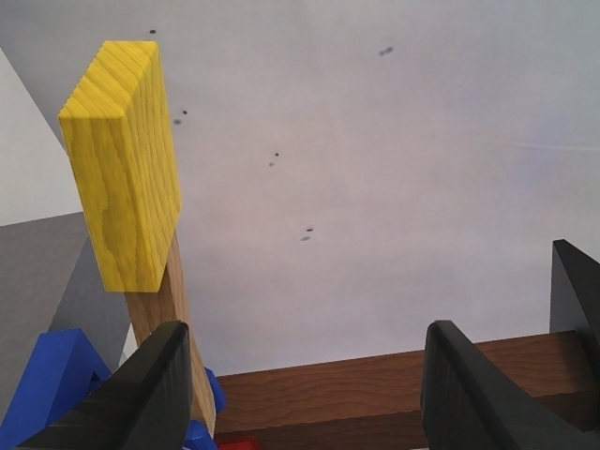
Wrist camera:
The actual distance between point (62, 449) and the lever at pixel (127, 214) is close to 2.5 inches.
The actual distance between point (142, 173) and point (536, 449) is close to 3.9 inches.
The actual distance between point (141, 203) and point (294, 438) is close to 6.4 inches.
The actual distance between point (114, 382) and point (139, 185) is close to 1.9 inches.
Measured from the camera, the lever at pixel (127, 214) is 5.7 inches away.
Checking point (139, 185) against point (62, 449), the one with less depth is point (62, 449).
